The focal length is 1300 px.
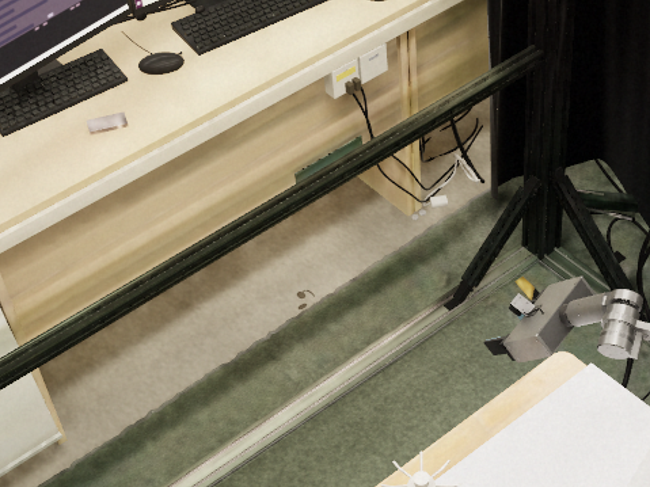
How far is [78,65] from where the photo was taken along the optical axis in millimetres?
3173

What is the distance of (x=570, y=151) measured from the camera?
3868 mm

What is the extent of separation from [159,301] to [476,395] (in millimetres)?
947

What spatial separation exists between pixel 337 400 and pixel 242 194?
584 mm

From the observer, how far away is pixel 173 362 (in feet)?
11.520

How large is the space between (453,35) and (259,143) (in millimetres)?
650

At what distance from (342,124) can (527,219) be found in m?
0.604

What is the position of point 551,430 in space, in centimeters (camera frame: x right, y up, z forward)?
(43.6, -36.1, 246.5)

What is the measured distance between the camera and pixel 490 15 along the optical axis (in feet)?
10.845

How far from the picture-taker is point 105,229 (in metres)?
3.069

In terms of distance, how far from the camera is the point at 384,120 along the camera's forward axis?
3499 millimetres

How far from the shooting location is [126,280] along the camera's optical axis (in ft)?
10.517

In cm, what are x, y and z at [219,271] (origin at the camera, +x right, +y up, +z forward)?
(-30.0, -8.2, 373.7)

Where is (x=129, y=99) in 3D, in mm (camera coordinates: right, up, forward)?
(-454, 335, 3096)

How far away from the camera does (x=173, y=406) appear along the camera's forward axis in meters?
3.406

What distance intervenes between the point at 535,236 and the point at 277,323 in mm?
755

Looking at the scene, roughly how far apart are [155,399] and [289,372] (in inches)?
14.03

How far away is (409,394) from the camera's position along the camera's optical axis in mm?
3362
